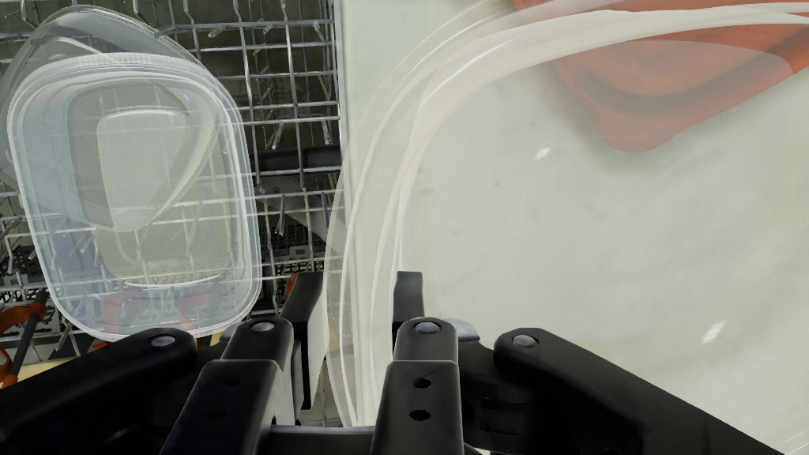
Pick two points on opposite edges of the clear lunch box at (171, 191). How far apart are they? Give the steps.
Physical span ≈ 15.9 cm
Endpoints: (26, 215), (251, 178)
Span in the image = √((251 − 26)² + (215 − 178)²) = 228 px
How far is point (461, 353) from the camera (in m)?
0.127
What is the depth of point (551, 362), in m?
0.112
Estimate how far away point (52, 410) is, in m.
0.099
